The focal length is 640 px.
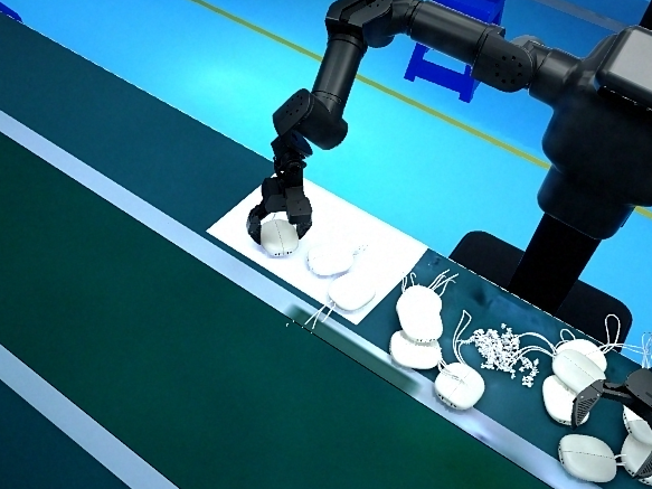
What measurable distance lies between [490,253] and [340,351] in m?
0.961

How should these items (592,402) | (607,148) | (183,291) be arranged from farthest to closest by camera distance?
(183,291), (607,148), (592,402)

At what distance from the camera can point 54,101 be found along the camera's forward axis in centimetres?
174.9

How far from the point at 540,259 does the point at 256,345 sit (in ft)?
2.724

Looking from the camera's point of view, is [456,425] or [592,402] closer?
[592,402]

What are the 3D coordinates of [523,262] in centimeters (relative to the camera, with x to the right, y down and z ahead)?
(53.5, 4.8, 174.4)

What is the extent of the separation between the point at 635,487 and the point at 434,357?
426 mm

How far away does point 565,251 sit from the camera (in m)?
1.643

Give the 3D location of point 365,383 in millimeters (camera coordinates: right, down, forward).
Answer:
(77, 272, 1269)

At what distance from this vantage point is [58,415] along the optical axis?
115.9 cm

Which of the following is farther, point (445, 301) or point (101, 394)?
point (445, 301)

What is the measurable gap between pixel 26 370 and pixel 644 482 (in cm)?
116.2

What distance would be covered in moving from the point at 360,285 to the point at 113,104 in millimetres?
894

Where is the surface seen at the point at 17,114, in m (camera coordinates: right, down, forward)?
(-0.818, -0.344, 1.696)

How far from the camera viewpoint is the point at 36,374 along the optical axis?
1.207 m

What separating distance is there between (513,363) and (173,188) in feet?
2.899

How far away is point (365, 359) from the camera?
1303 mm

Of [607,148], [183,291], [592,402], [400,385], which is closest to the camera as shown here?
[592,402]

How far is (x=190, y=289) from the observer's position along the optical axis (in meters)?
1.375

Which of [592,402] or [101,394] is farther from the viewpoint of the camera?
[101,394]

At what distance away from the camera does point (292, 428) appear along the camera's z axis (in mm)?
1191

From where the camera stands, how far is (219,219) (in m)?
1.521

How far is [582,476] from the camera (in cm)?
116.8
